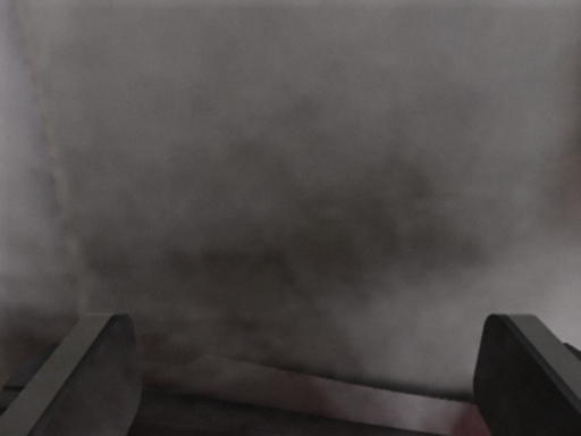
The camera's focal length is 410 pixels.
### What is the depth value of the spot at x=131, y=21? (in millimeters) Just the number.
68

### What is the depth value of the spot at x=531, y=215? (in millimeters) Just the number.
100

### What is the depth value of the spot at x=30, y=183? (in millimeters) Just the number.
102

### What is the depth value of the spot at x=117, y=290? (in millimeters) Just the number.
120

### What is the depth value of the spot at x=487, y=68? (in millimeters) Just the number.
74

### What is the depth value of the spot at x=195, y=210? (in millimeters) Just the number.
98

